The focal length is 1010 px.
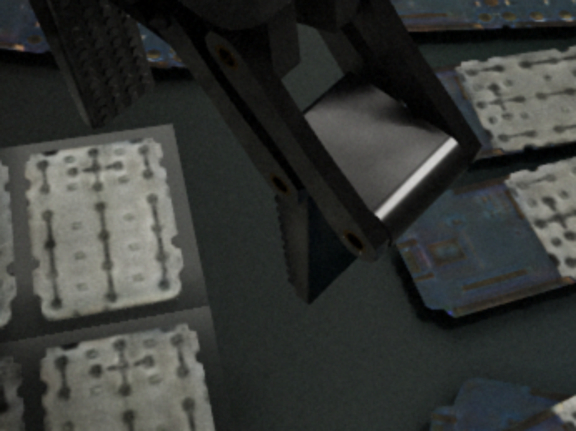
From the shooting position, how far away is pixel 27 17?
0.40 m

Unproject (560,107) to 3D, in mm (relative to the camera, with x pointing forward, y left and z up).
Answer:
(384, -104, 41)

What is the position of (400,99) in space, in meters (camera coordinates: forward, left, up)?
(0.211, -0.024, 0.024)

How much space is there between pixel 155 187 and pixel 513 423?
0.475 ft

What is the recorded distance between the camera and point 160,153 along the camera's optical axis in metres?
0.37

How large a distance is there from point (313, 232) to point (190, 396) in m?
0.10

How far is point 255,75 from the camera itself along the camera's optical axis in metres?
0.18

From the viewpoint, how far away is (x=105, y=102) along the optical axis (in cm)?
28.9

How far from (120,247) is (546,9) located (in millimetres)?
204

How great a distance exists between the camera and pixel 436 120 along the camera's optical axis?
0.20 meters

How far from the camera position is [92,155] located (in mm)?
366

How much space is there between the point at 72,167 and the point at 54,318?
0.06 meters

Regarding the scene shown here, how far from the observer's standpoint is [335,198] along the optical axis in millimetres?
189

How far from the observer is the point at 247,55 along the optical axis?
0.18 meters

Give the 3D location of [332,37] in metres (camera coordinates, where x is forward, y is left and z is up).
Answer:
(0.209, -0.009, 0.037)

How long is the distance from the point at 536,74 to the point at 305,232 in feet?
0.66

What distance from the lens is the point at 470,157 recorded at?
7.98 inches
